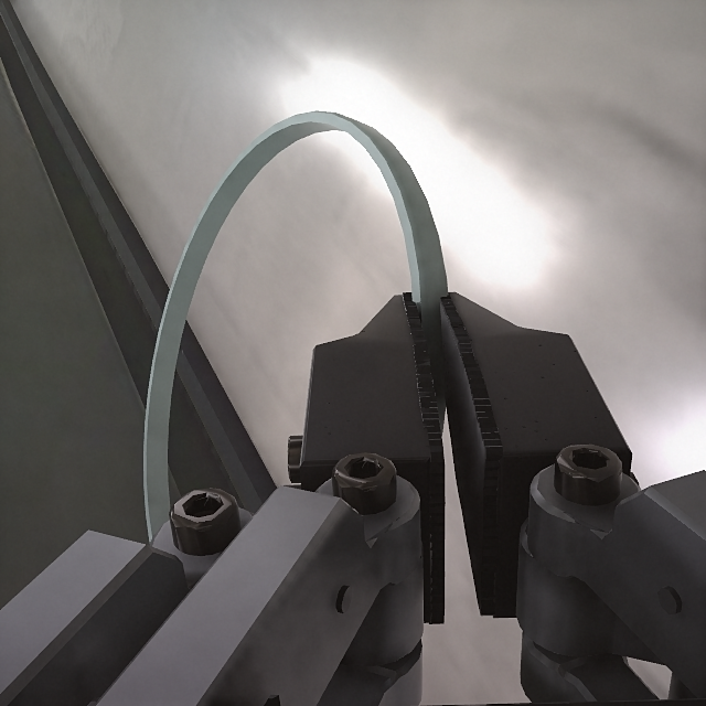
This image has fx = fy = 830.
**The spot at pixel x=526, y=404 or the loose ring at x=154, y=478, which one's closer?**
spot at pixel x=526, y=404

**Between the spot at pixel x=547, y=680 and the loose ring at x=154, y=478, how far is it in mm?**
146

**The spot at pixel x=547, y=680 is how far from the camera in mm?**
74

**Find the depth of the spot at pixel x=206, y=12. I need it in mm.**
371

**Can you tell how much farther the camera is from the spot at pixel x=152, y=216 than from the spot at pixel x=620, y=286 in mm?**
227

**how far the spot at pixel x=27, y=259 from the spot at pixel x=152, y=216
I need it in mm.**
70

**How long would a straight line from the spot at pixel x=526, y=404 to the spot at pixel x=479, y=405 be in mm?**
5

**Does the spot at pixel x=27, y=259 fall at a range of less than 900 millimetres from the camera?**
yes

